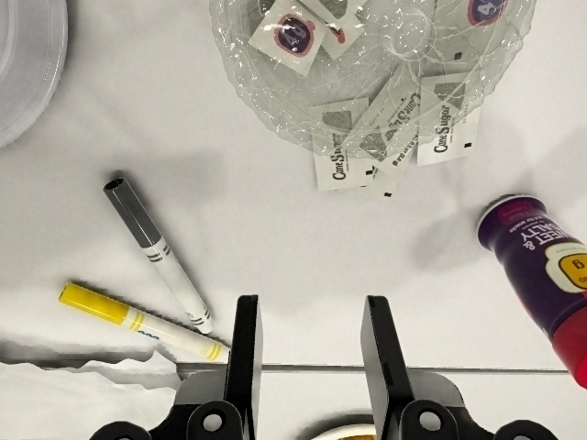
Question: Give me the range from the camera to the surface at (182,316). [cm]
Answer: 33.7 cm.

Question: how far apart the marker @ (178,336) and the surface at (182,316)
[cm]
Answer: 1.6 cm.

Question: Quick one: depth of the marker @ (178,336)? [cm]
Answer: 33.1 cm.

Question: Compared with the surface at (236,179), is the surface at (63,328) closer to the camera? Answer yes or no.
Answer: No.

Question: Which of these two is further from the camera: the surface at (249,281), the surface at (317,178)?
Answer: The surface at (249,281).

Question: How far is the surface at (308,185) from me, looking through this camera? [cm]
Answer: 27.7 cm.

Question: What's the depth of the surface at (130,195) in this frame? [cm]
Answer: 25.9 cm.

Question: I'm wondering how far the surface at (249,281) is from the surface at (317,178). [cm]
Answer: 10.1 cm.

